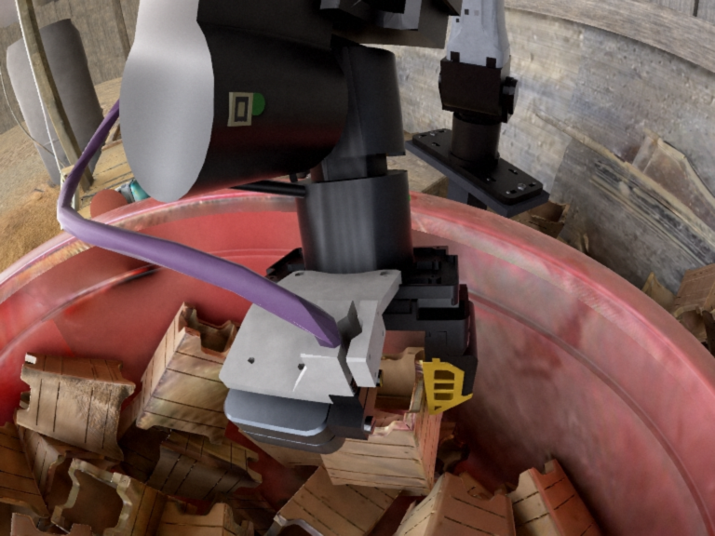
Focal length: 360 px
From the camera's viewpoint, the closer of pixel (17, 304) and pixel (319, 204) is pixel (319, 204).
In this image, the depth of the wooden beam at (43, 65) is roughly 64.5 cm.
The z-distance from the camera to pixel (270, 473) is 35.8 cm.
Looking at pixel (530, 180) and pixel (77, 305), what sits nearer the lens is pixel (77, 305).
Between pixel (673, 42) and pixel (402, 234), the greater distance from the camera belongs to pixel (673, 42).
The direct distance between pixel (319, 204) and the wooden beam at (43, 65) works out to 118.1 cm.
